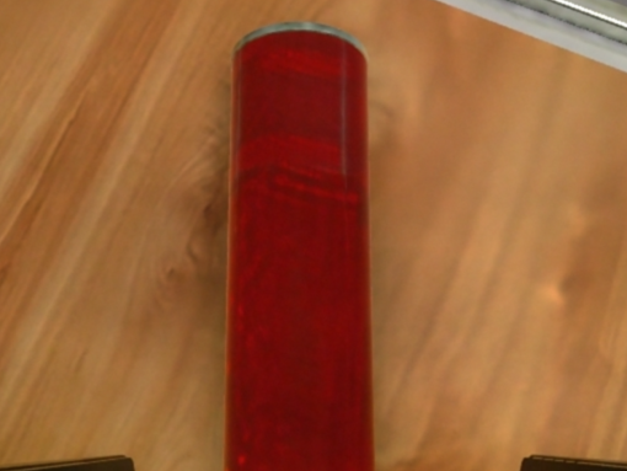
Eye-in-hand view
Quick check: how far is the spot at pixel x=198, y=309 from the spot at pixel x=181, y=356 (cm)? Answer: 1.5 cm
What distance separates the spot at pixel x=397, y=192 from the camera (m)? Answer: 0.158 m
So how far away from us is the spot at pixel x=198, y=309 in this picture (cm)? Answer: 15.0 cm
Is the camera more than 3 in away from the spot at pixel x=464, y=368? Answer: yes
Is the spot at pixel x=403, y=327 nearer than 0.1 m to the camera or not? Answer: no
